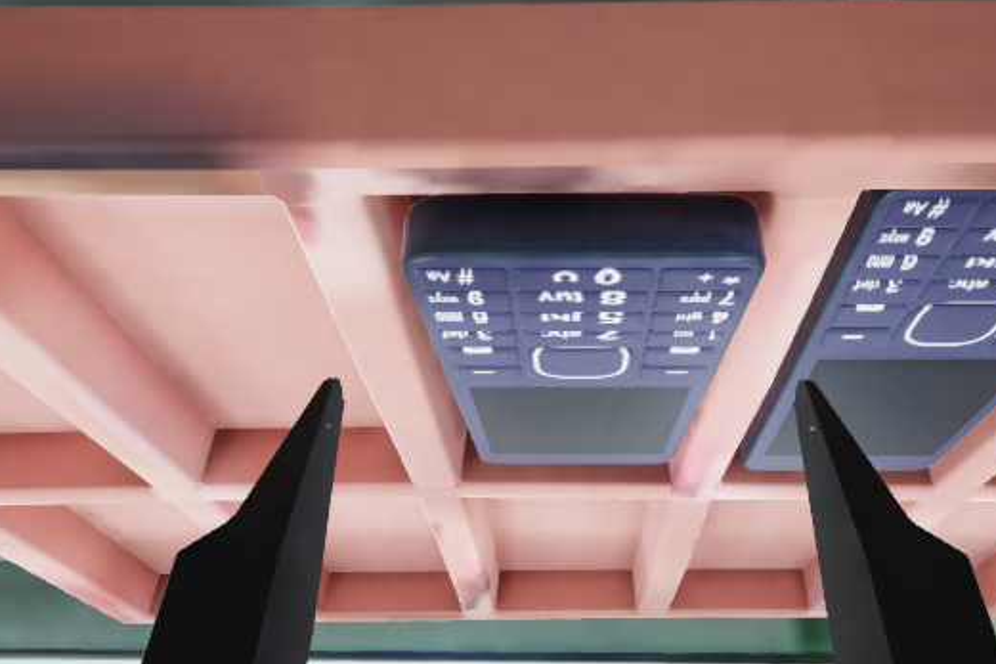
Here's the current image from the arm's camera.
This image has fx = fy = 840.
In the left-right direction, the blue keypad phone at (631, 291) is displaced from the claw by 9 millimetres to the right.
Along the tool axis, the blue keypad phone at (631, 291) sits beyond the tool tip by 6 millimetres.
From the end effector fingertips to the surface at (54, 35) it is 96 millimetres.
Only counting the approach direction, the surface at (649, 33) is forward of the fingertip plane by 31 millimetres.
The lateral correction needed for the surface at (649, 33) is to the right.
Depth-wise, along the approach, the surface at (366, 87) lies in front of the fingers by 21 millimetres.
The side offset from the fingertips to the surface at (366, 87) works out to 30 millimetres to the left.
